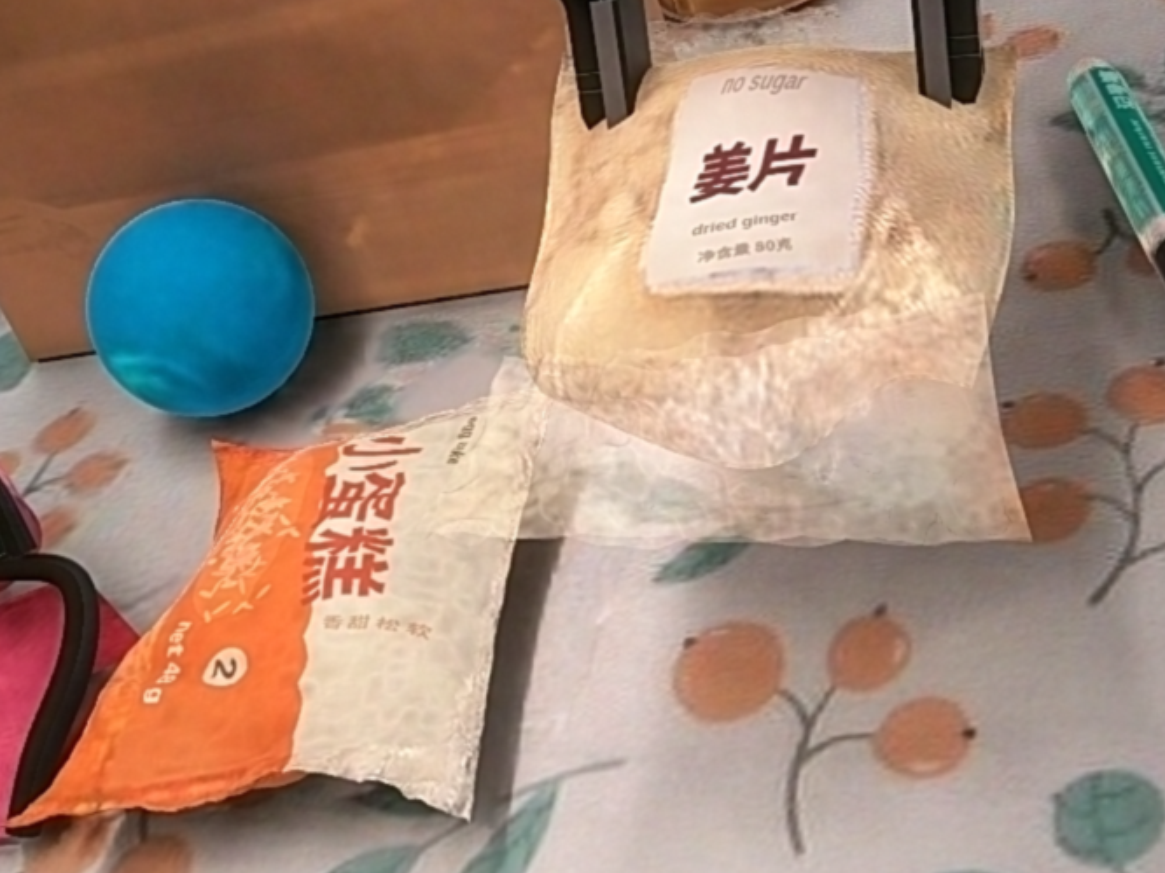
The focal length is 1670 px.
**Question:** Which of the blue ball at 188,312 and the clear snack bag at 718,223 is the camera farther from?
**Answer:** The more distant is the blue ball.

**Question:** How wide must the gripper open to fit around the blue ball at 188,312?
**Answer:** Maybe 6.2 cm.

